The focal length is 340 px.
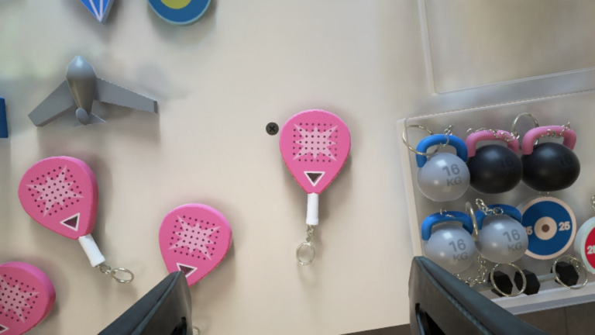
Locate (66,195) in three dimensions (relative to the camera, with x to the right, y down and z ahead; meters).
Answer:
(-0.136, 0.016, 0.203)

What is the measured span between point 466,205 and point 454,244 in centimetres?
3.2

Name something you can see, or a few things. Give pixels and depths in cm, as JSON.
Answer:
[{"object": "pink paddle keychain", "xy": [287, 138], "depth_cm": 20.6}]

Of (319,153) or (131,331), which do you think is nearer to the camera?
(131,331)

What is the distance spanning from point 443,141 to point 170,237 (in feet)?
0.557

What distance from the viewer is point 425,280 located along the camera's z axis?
0.085 meters

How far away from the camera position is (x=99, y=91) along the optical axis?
0.201 metres

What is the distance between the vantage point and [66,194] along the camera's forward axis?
7.99 inches

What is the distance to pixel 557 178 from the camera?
191 mm

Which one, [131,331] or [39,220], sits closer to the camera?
[131,331]

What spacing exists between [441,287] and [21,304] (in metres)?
0.241

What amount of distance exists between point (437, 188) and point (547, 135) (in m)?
0.073

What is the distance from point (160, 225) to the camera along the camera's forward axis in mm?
207

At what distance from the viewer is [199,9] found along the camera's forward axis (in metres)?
0.203

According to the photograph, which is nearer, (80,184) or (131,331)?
(131,331)

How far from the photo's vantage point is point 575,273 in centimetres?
20.9

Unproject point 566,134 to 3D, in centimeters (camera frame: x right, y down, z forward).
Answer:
(15.5, -1.9, 19.8)

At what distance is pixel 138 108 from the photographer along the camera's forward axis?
0.203m
